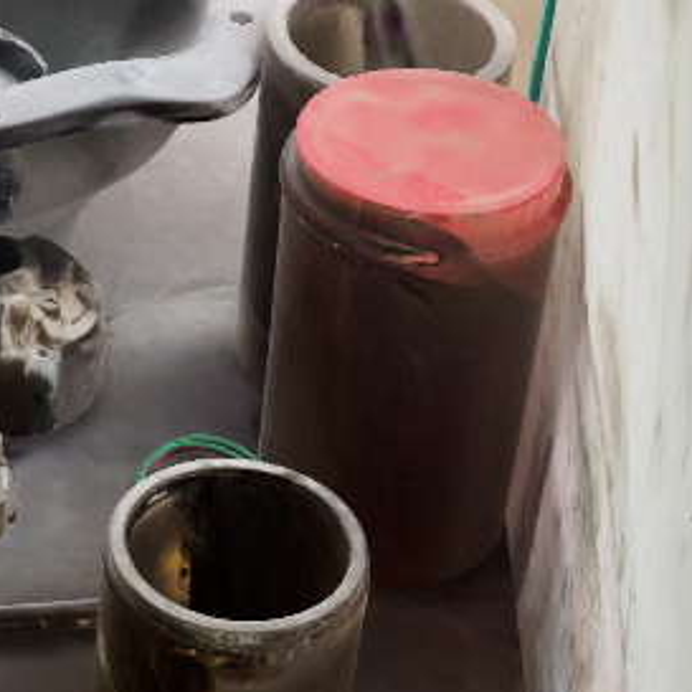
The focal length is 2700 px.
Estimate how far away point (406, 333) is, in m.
1.250
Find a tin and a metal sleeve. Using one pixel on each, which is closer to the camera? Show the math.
Tin: pixel (422, 467), depth ~ 130.6 cm
Metal sleeve: pixel (214, 637), depth ~ 113.2 cm
Depths: 113.2 < 130.6
Closer: metal sleeve
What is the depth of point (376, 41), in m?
1.434
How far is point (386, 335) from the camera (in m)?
1.253
